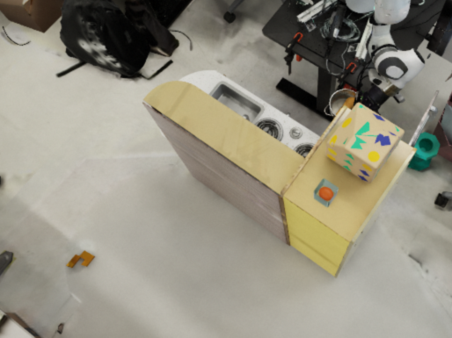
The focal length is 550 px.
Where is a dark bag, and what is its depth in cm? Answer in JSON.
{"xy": [148, 25], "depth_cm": 299.0}
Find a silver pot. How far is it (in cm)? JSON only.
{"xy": [339, 98], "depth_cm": 222.8}
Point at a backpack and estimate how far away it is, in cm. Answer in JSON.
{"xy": [102, 32], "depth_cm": 290.0}
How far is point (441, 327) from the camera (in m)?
2.539
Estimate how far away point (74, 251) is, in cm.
284.9
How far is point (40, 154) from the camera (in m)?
3.069
